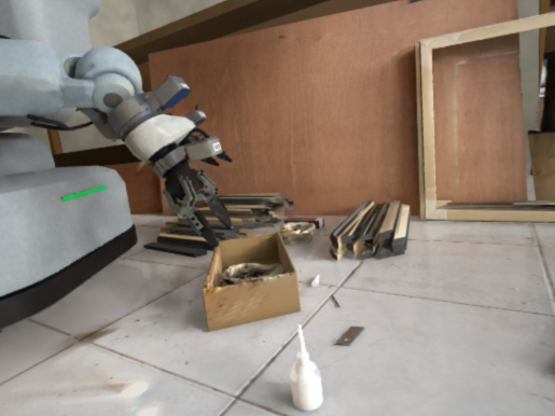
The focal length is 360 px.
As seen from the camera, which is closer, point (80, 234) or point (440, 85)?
point (80, 234)

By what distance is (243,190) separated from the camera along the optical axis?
4.312 feet

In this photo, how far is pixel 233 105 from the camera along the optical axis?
129.5 centimetres

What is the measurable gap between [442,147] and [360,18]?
1.472 feet

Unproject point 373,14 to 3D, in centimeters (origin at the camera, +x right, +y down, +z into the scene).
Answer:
(27.9, -56.6, 106.1)

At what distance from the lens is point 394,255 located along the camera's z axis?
2.508ft

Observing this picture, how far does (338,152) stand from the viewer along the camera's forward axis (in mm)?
1148

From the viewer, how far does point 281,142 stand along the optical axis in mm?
1229

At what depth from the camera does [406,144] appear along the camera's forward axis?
1.06m

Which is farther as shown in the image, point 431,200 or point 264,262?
point 431,200

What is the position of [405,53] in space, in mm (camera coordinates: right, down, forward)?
(362, -439, 1036)

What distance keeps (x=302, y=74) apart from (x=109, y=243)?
785mm

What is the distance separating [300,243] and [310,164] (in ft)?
1.20

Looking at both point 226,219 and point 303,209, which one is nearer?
point 226,219

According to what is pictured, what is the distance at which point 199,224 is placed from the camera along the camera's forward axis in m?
0.51

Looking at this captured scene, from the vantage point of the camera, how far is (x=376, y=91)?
1.08 metres

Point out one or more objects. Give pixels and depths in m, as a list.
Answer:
- brown box (278,296): 0.556 m
- white glue bottle (311,400): 0.363 m
- long frame moulding (402,226): 0.815 m

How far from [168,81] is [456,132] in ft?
2.65
